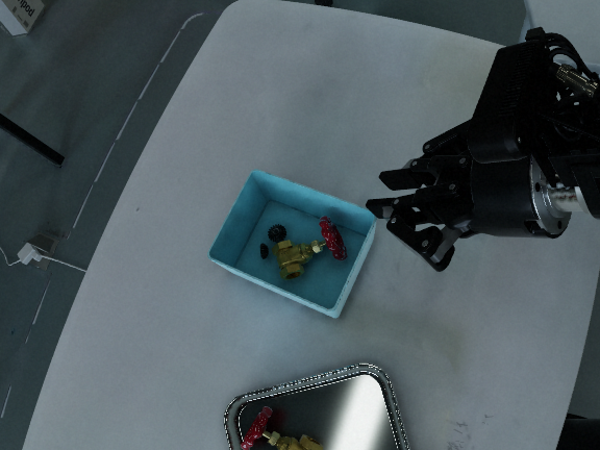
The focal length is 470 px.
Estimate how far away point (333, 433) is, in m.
0.459
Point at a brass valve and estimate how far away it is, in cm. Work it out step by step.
Position in the image: (286, 259)
Edge pixels: (276, 259), (341, 235)
Span in pixels = √((341 − 276)² + (259 − 235)²) = 69 px
Physical span ≈ 7.3 cm
Distance = focal length × physical span ÷ span in pixels = 470 × 7.3 ÷ 69 = 49.7 cm
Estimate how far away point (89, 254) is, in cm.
143.9
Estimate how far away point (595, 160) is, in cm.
21.9
